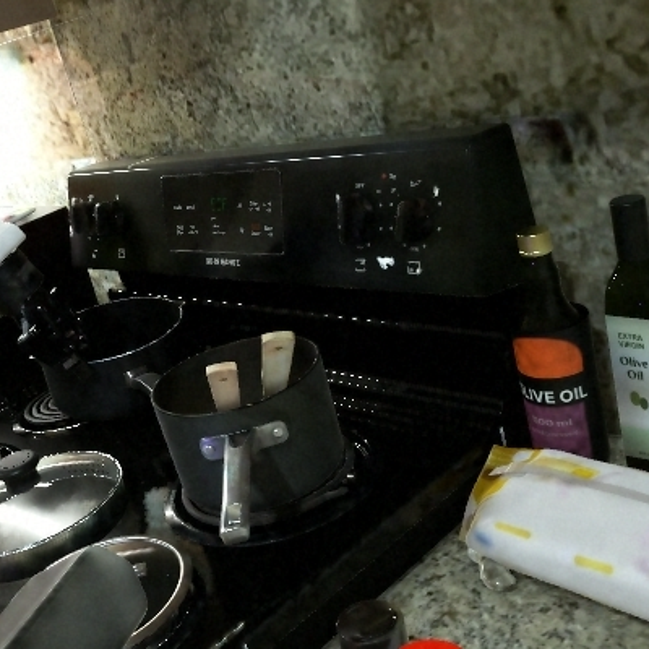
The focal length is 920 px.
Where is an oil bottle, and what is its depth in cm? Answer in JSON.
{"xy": [554, 372], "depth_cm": 85.1}
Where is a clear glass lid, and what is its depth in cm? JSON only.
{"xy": [78, 485], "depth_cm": 96.8}
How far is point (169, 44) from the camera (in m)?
1.233
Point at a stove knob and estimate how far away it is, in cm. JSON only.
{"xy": [357, 231], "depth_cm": 96.1}
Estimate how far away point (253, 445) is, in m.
0.806
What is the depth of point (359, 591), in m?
0.806
